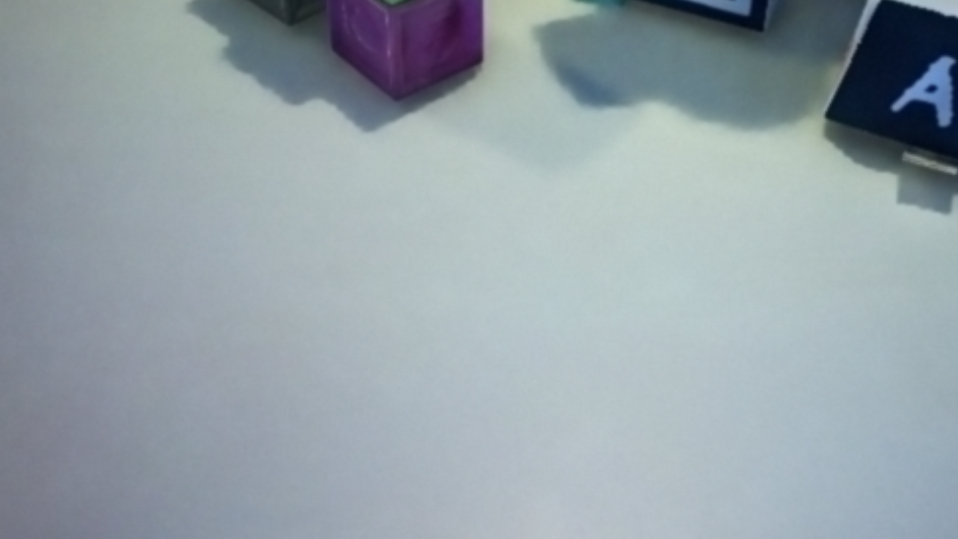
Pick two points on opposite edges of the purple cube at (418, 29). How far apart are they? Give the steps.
Real size: about 7.5 cm
Edges: (328, 29), (482, 29)
Size in pixels = 482 - 328 = 154 px
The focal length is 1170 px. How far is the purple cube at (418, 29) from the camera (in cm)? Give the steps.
Depth = focal length * real size / size in pixels = 1170 * 7.5 / 154 = 57.0 cm
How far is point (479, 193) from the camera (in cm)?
51.4
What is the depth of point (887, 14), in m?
0.518
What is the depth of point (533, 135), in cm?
54.7
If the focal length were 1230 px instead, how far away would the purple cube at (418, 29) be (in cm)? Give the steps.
Depth = focal length * real size / size in pixels = 1230 * 7.5 / 154 = 59.9 cm
